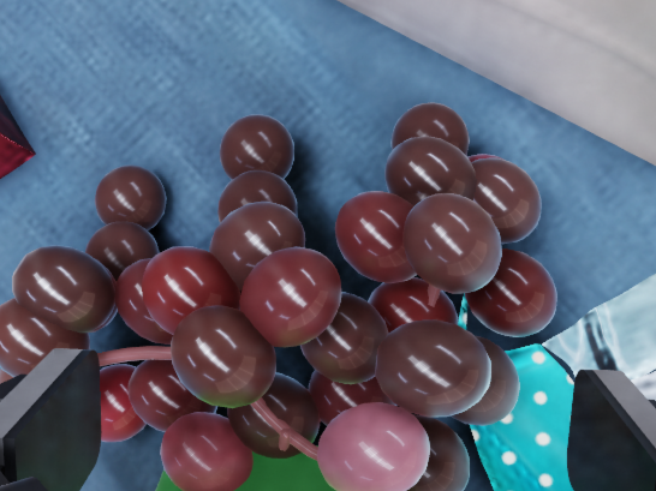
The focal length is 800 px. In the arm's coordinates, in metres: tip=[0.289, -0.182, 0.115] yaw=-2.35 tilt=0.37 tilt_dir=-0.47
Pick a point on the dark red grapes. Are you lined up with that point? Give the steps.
Dark red grapes: at (398, 235)
Spot straight below the gripper: (352, 386)
Error right in the picture ≈ 0.011 m
Error up in the picture ≈ 0.033 m
Picture right, in the arm's axes = (cos(yaw), sin(yaw)) = (cos(-2.35), sin(-2.35)) = (-0.703, -0.711)
Picture up, in the arm's axes = (-sin(yaw), cos(yaw)) = (0.711, -0.703)
Move = error right * picture right + error up * picture up = 0.011 * (-0.703, -0.711) + 0.033 * (0.711, -0.703) = (0.016, -0.031) m
Target = tip + move = (0.289, -0.182) + (0.016, -0.031) = (0.305, -0.213) m
Distance to move = sqrt(0.016^2 + (-0.031)^2) = 0.035 m
Lined up (within 0.02 m)? 0.035 >= 0.02, so no
